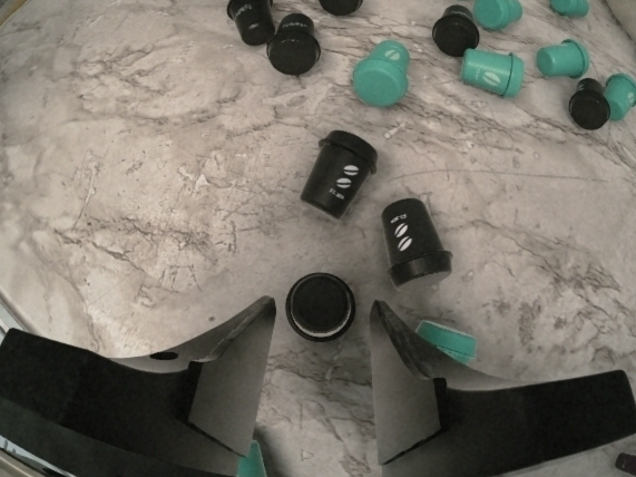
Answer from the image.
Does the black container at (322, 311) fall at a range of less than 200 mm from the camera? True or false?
True
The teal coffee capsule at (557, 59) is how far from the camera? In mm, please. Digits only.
203
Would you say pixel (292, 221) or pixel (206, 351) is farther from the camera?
pixel (292, 221)
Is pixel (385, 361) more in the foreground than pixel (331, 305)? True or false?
True
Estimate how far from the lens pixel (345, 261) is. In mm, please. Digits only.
192
